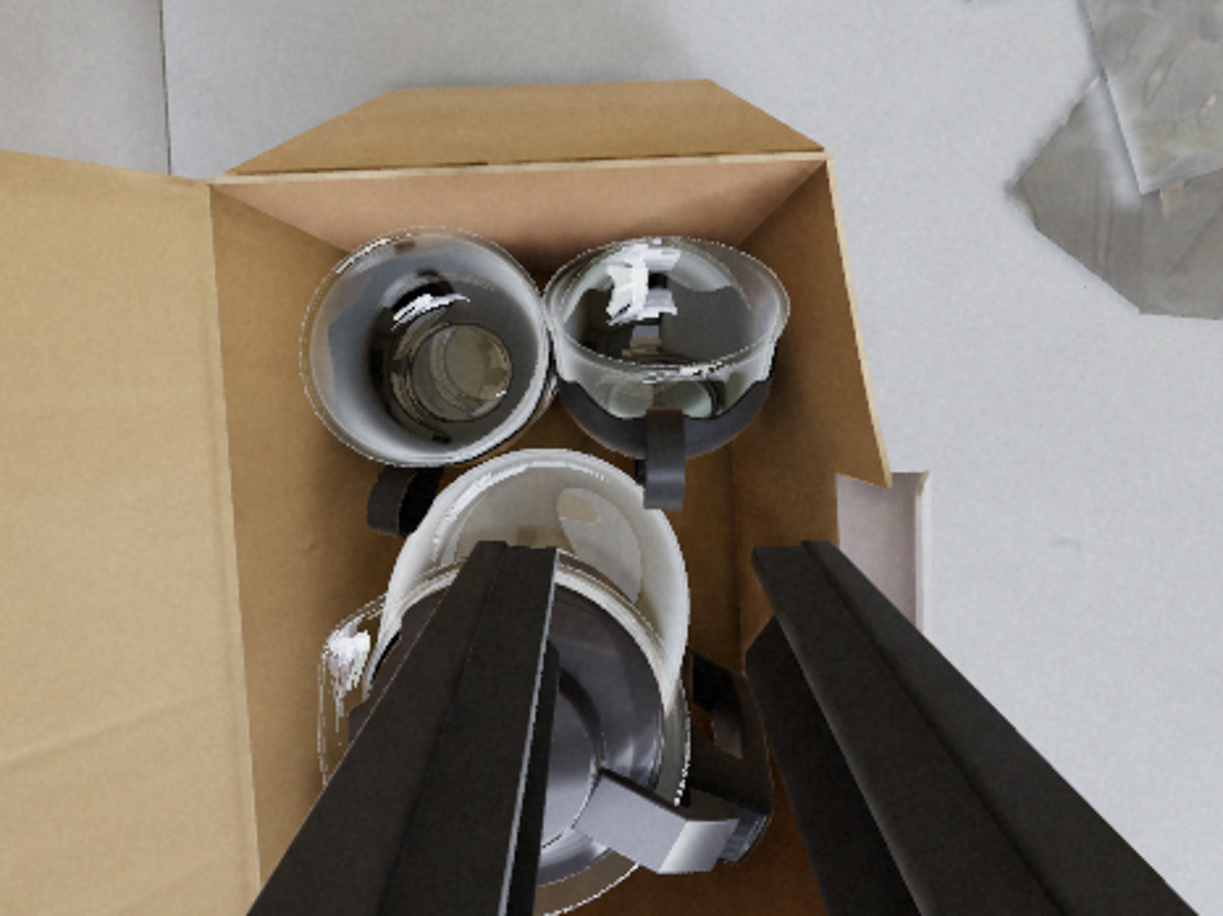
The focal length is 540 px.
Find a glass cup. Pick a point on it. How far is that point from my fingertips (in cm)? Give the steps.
Where the fingertips would meet: at (654, 616), depth ≈ 8.1 cm
Glass cup: at (434, 392), depth ≈ 20.4 cm
Ahead = object depth - fingertip depth = 20.4 - 8.1 = 12.3 cm
Right of the fingertips ≈ -7.2 cm
Down from the fingertips ≈ -3.2 cm
Distance = √(ahead² + right² + down²) = √(12.3² + (-7.2)² + (-3.2)²) = 14.6 cm
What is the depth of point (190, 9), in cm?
25.1
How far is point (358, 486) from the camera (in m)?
0.195
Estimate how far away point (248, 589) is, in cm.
13.3
